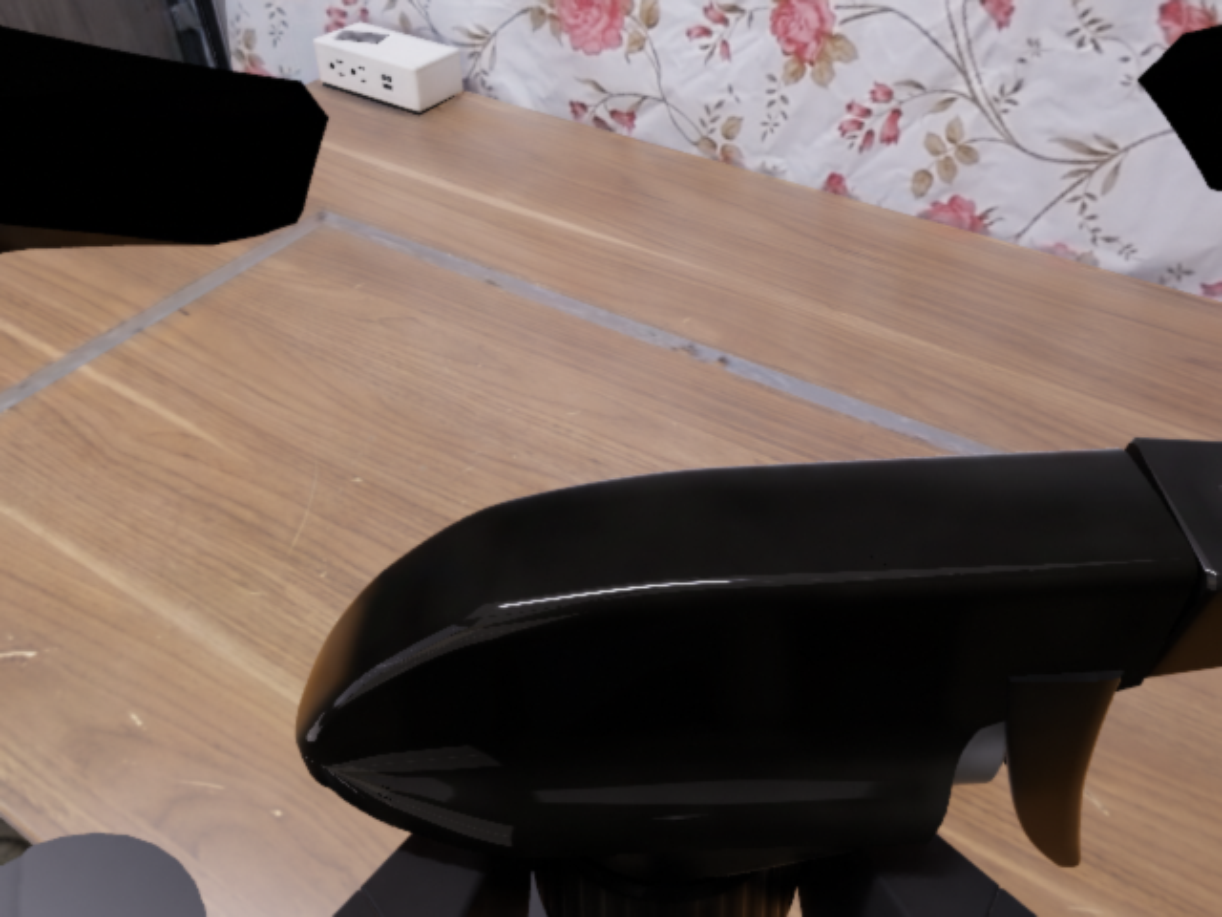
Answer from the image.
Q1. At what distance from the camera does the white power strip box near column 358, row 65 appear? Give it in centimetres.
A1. Roughly 94.8 centimetres.

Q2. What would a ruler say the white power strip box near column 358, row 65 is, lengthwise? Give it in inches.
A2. It's 6.1 inches long.

